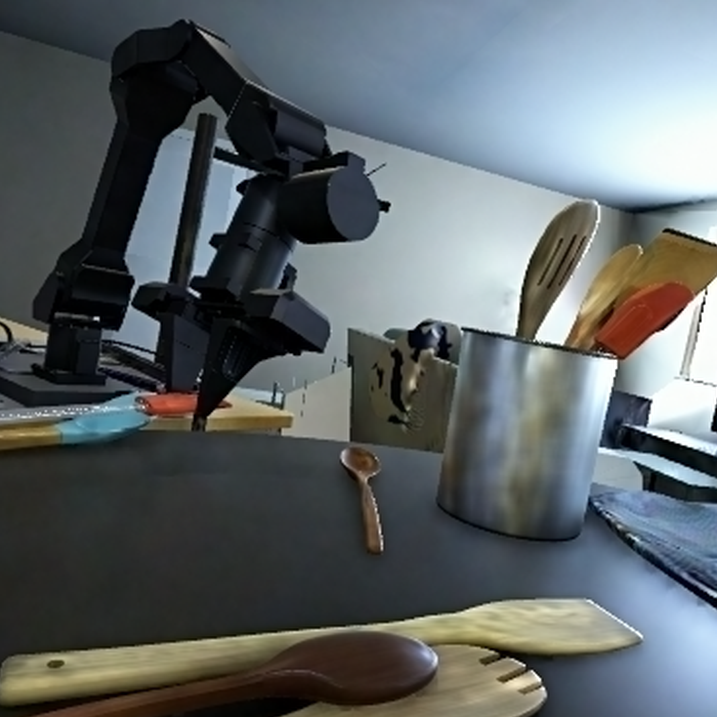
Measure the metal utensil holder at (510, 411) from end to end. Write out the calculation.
Physical size ≈ 15.7 cm
Edge pixels: (502, 535), (540, 340)
Apparent size = √((540 − 502)² + (535 − 340)²) = 199 px
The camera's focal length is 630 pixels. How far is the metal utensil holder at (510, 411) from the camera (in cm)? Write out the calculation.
Depth = focal length × physical size ÷ apparent size = 630 × 15.7 ÷ 199 = 49.7 cm
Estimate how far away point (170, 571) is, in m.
0.336
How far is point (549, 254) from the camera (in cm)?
44.7
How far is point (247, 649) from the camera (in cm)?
26.2
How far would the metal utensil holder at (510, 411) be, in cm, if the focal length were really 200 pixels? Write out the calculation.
Depth = focal length × physical size ÷ apparent size = 200 × 15.7 ÷ 199 = 15.8 cm
